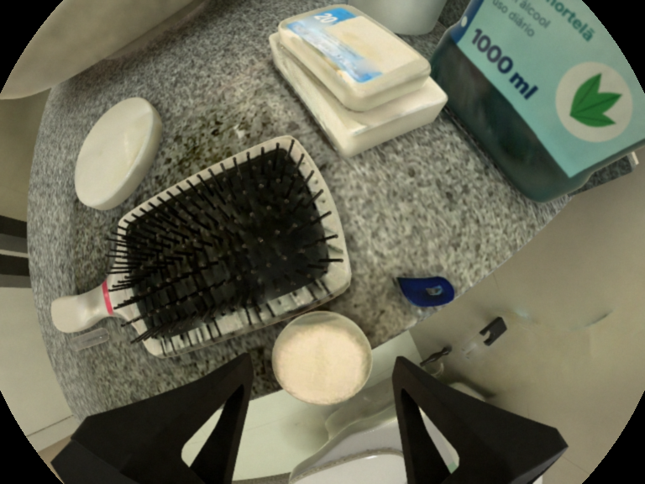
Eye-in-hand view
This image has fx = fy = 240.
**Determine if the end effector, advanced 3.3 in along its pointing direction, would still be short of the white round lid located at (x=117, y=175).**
no

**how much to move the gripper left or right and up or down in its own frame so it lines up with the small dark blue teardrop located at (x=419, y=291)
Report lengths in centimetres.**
right 4.6 cm / up 2.8 cm

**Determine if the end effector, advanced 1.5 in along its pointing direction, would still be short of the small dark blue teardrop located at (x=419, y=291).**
no

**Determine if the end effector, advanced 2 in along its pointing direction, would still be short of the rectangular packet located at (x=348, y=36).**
no

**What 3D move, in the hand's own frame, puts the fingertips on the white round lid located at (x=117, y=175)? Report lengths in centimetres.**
left 12.7 cm / up 9.0 cm / forward 3.4 cm

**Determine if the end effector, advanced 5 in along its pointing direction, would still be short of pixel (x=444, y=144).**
no

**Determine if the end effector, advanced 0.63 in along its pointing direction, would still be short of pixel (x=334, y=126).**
yes

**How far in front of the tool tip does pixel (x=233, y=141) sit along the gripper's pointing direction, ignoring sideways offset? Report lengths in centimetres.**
5.6 cm

